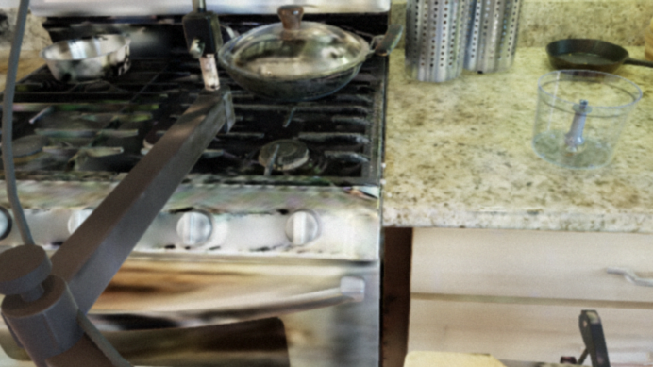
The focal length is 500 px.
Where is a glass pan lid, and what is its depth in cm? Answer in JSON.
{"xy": [252, 54], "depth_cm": 83.3}
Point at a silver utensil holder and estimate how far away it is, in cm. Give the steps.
Position in the image: (416, 69)
Endpoints: (404, 39), (465, 41)
Apparent size = √((465 - 404)² + (41 - 39)²) = 61 px
Physical size ≈ 11.7 cm
Depth = focal length · physical size / apparent size = 500 · 11.7 / 61 = 95.9 cm
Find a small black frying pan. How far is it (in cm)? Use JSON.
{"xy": [602, 58], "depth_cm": 106.0}
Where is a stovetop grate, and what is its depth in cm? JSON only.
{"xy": [164, 63], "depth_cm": 105.8}
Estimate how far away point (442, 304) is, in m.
0.78
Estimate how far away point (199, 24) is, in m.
0.38
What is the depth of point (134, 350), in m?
0.80
